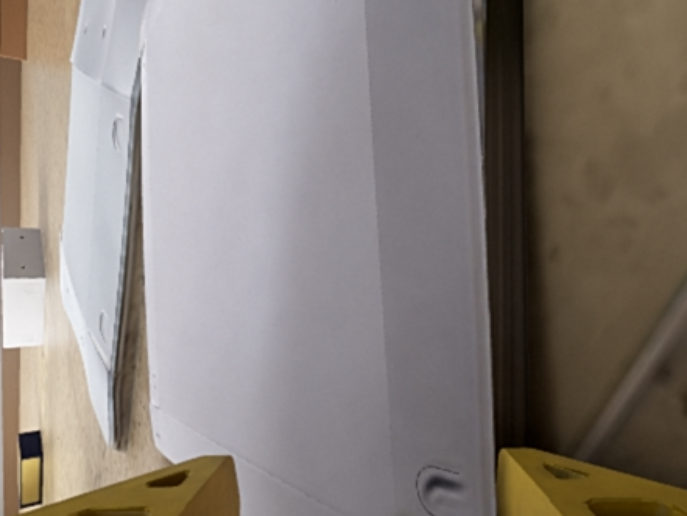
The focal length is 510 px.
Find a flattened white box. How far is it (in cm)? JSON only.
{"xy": [102, 167], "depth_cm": 38.9}
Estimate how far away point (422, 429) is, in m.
0.101
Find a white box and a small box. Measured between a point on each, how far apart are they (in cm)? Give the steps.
White box: at (25, 254), depth ~ 116.3 cm
Small box: at (27, 491), depth ~ 128.0 cm
Difference in the image plane ~ 58.9 cm
Depth difference = 128.0 - 116.3 = 11.7 cm
Straight-line distance = sqrt(difference in the image plane**2 + depth difference**2) = sqrt(58.9**2 + 11.7**2) = 60.1 cm
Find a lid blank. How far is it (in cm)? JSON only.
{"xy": [298, 334], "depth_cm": 14.1}
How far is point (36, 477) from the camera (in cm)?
127.9
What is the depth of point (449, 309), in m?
0.097
